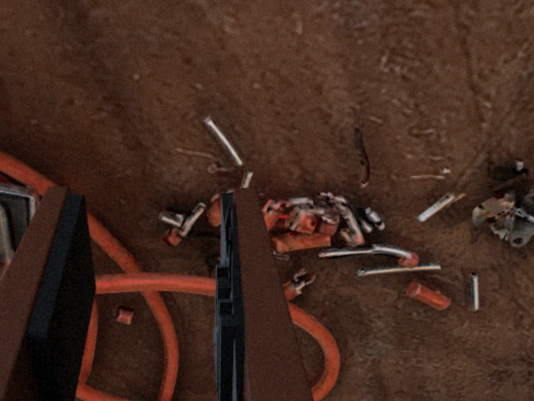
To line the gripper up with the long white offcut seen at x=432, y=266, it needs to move 114 mm right.
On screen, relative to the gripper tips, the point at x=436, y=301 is lower.
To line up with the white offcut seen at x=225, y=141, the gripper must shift right.
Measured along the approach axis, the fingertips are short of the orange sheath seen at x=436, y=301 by 110 mm.
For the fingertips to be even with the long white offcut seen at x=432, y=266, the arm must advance 113 mm.
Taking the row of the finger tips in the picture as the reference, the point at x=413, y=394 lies below it.
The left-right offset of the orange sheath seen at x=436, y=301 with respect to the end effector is 119 mm right.
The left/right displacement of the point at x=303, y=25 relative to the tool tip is 46 mm right.
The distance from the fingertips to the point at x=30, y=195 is 138 mm.
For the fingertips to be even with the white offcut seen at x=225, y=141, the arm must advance 118 mm.
